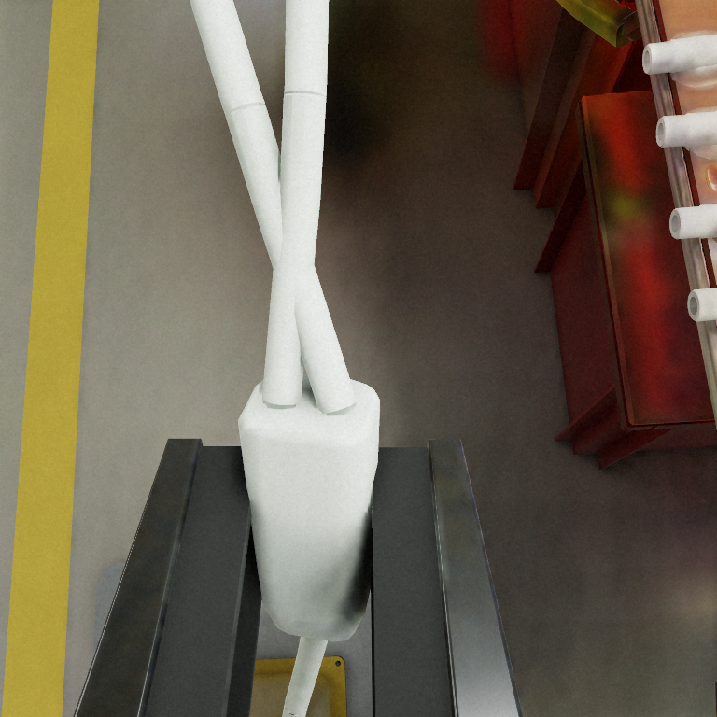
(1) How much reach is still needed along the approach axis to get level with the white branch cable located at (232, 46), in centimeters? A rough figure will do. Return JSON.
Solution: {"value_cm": 2}
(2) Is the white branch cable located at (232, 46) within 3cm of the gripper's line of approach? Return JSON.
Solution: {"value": false}
